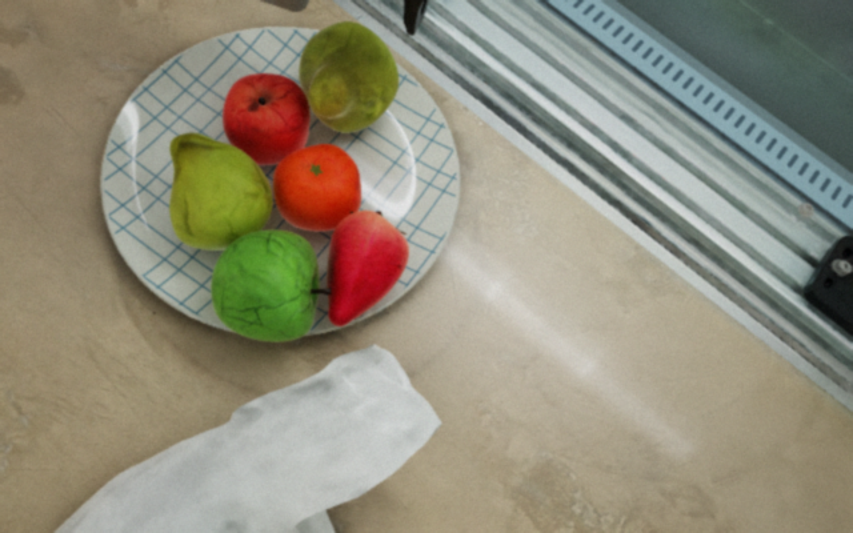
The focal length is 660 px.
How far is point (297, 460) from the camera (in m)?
0.343
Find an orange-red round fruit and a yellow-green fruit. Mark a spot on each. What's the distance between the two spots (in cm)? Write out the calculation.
Orange-red round fruit: at (313, 204), depth: about 42.8 cm
Yellow-green fruit: at (220, 197), depth: about 40.5 cm
Difference across the image: about 5.3 cm
Depth difference = 42.8 - 40.5 = 2.3 cm
Total distance = sqrt(difference across the image^2 + depth difference^2) = sqrt(5.3^2 + 2.3^2) = 5.8 cm
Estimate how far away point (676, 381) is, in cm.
47.4
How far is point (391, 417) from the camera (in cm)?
35.6
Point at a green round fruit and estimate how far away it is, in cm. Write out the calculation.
Pixel: (284, 284)
Opposite edges: (243, 235), (291, 339)
Apparent size = sqrt((291 - 243)^2 + (339 - 235)^2) = 115 px
Physical size: about 7.0 cm
Depth = focal length * physical size / apparent size = 660 * 7.0 / 115 = 40.2 cm
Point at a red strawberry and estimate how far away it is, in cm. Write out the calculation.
Pixel: (352, 253)
Opposite edges: (367, 210), (367, 308)
Apparent size = 308 - 210 = 98 px
Physical size: about 6.2 cm
Depth = focal length * physical size / apparent size = 660 * 6.2 / 98 = 41.8 cm
